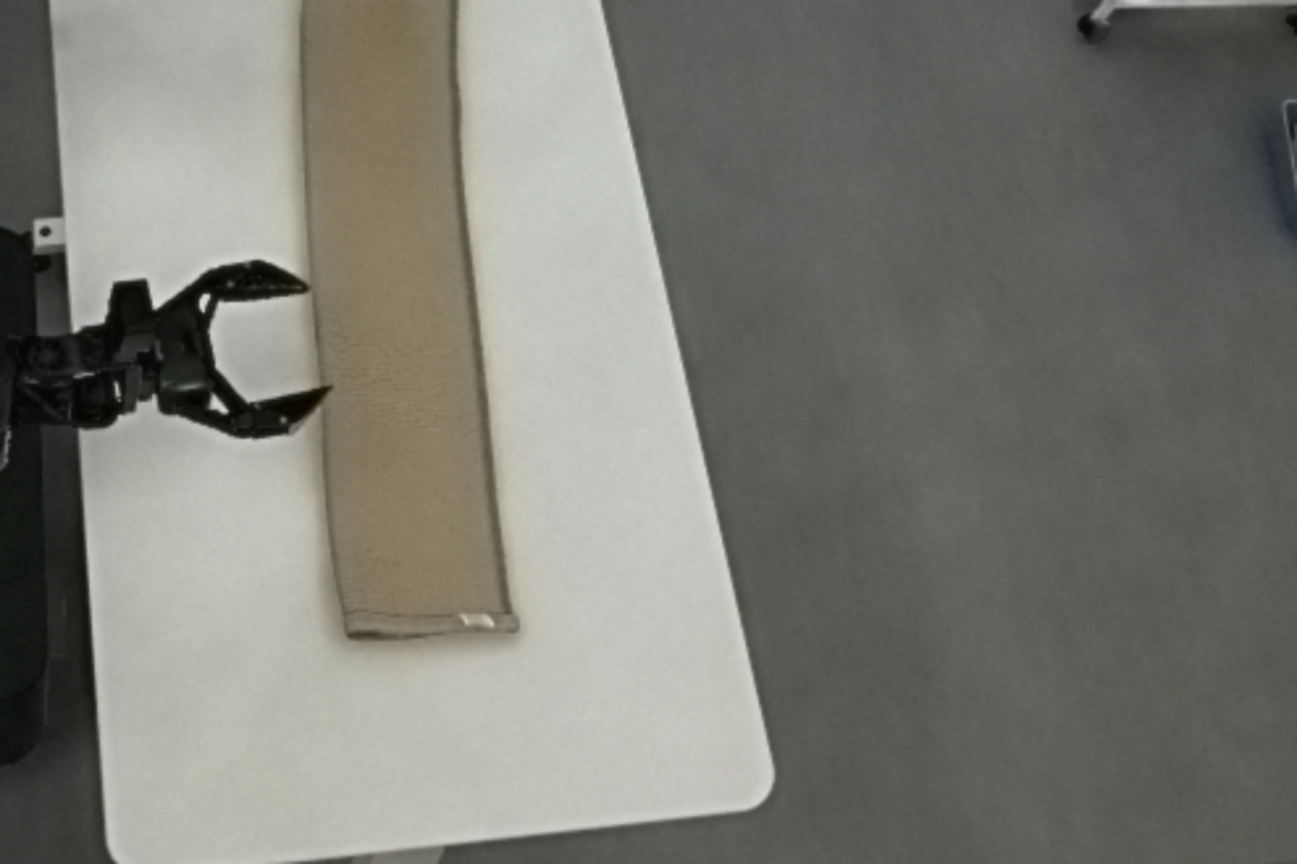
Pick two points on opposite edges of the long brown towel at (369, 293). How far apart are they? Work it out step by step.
Real size ≈ 16.5 cm
Opposite edges: (312, 299), (474, 284)
Size in the image = √((474 − 312)² + (299 − 284)²) = 163 px
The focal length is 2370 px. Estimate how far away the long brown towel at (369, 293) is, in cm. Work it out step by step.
Distance from the camera = focal length × real size ÷ size in the image = 2370 × 16.5 ÷ 163 = 239.9 cm
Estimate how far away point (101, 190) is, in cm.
235.9
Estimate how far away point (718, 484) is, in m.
3.223
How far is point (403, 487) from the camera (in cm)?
222.8
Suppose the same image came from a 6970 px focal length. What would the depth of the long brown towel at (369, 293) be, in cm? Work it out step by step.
Distance from the camera = focal length × real size ÷ size in the image = 6970 × 16.5 ÷ 163 = 705.6 cm
